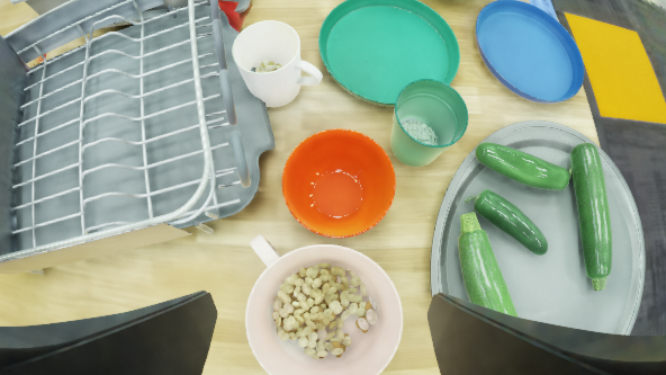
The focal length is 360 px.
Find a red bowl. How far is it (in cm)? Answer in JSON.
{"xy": [325, 163], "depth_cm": 39.3}
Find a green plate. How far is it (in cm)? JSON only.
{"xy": [370, 64], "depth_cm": 44.8}
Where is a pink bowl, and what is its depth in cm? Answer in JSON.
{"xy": [302, 373], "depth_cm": 28.3}
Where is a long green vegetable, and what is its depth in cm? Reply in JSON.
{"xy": [471, 250], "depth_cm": 33.2}
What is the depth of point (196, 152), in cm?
34.8
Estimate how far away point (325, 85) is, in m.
0.440
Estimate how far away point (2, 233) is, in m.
0.293
